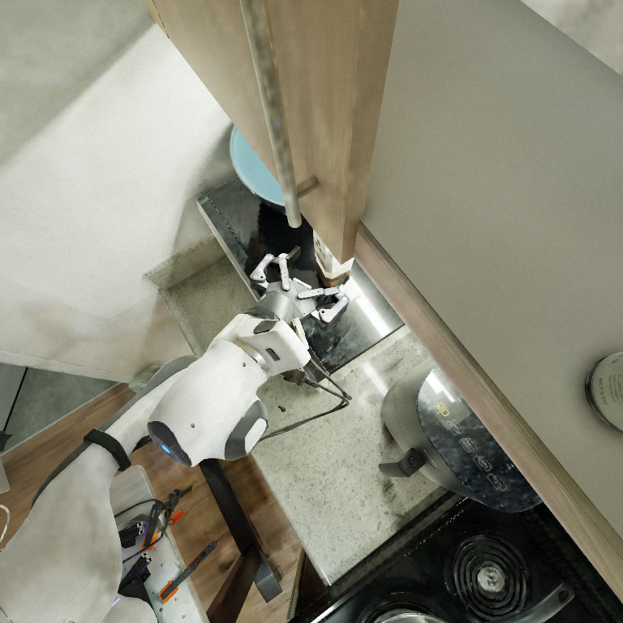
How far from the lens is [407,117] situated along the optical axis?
299mm

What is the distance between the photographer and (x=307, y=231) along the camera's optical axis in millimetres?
695

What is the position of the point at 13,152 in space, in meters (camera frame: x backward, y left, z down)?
(-0.497, 0.444, -0.236)

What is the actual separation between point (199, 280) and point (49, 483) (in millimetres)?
693

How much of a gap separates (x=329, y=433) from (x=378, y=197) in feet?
2.263

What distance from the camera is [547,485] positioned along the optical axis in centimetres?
24.1

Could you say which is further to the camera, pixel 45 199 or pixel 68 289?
pixel 68 289

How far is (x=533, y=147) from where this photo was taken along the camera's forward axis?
28.3 cm

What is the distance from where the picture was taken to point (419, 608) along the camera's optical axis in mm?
698

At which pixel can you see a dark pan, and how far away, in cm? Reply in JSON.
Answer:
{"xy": [546, 606], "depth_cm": 58.9}

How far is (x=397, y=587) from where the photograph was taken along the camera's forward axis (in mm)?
693

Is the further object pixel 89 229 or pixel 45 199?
pixel 89 229

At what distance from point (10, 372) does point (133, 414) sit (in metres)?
1.849

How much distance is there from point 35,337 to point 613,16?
1167 millimetres

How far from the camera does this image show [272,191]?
2.303 ft

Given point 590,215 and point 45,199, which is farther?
point 45,199

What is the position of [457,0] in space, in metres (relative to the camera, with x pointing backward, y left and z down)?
(-0.340, -0.149, -0.318)

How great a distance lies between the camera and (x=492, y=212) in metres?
0.266
